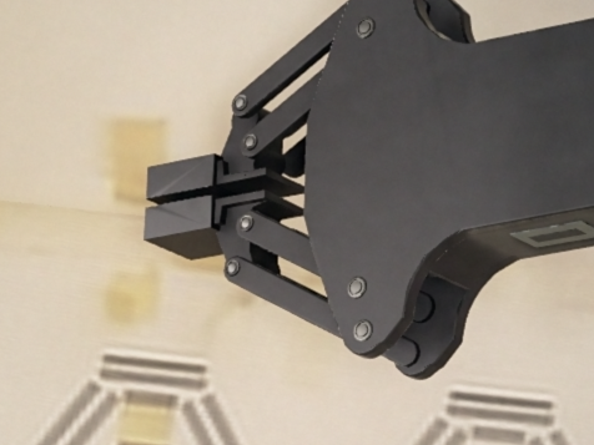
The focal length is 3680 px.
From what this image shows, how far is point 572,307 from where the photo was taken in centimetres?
89.4

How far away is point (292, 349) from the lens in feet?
2.92

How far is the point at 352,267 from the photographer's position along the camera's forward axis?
2.616 ft

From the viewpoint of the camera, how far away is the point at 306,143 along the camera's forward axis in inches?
32.07

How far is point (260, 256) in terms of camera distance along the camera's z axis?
2.712 feet

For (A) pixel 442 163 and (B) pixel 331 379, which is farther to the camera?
(B) pixel 331 379

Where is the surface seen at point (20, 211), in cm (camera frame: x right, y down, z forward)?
(-6.7, -0.3, 89.3)

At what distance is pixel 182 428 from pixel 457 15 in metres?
0.13

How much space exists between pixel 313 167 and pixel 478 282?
0.04 meters

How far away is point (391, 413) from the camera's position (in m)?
0.89

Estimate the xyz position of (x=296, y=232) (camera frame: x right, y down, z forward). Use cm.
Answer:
(0.0, 0.2, 81.3)

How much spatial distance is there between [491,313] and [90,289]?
3.83 inches

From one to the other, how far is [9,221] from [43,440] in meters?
0.05

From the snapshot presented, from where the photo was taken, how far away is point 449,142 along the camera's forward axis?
31.14 inches

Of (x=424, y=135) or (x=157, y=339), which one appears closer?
(x=424, y=135)

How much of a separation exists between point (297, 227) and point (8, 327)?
0.243ft

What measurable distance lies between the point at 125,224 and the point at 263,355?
4.6cm

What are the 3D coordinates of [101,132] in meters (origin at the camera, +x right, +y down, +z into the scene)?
(-0.047, -0.022, 0.892)

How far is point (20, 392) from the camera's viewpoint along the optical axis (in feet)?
2.90

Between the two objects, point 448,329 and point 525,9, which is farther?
point 525,9

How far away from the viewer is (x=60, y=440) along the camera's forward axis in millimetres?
882
